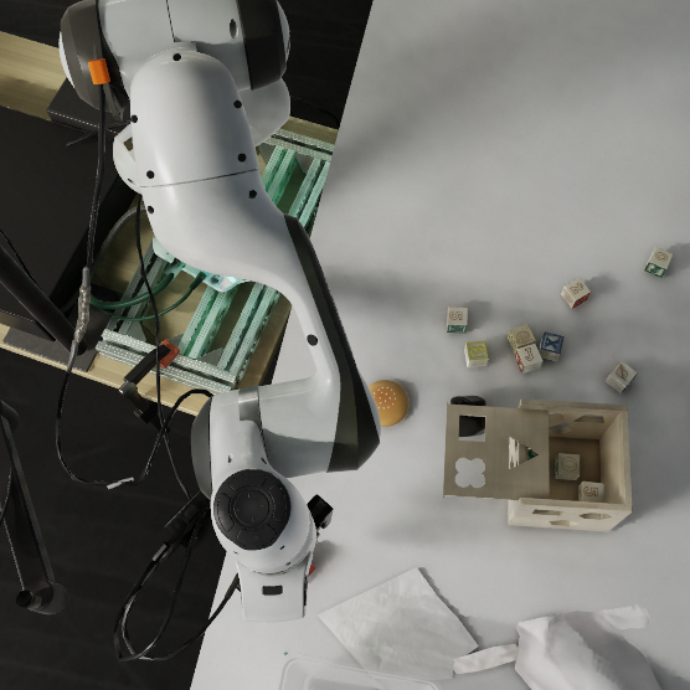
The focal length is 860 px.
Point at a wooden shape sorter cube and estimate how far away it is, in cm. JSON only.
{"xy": [552, 505], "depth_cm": 107.0}
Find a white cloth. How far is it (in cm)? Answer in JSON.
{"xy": [557, 639], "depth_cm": 111.0}
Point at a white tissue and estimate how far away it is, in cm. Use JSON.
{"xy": [367, 626], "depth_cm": 115.0}
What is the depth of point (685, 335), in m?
1.308
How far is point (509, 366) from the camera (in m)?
1.295
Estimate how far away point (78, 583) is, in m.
2.215
